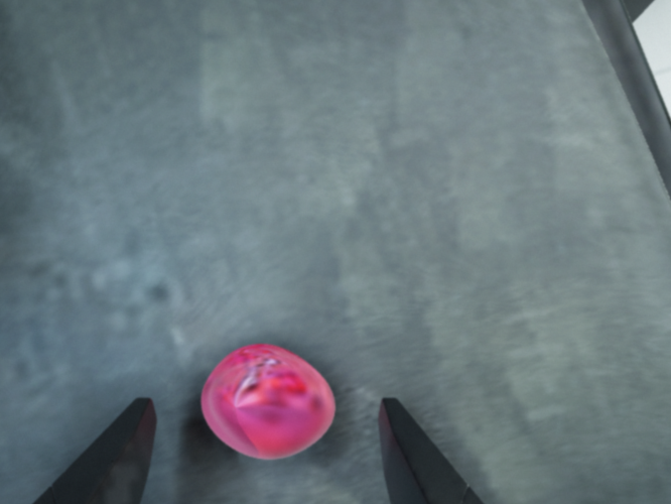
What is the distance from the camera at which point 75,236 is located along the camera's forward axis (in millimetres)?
154

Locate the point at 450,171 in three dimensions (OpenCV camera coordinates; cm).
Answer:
(3.8, -2.5, 17.2)

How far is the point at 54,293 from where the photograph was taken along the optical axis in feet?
0.49

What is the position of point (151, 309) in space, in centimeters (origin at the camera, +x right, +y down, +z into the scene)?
(-6.2, 2.1, 14.9)

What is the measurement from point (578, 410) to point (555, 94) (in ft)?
0.36

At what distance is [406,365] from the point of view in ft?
0.50

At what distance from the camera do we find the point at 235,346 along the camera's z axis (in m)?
0.15

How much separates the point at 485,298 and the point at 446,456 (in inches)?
2.09

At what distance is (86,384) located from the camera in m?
0.14

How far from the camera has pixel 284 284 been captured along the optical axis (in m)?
0.16

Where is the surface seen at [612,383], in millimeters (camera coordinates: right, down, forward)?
(89, 45, 156)

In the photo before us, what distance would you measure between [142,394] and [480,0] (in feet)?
0.60

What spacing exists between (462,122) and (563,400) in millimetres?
100

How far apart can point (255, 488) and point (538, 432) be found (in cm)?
9.3

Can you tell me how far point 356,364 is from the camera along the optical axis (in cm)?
15.1

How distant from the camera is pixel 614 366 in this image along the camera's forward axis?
0.16 m

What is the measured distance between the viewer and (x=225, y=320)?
151mm

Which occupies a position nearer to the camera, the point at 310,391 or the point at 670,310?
the point at 310,391

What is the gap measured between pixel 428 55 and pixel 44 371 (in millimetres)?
172
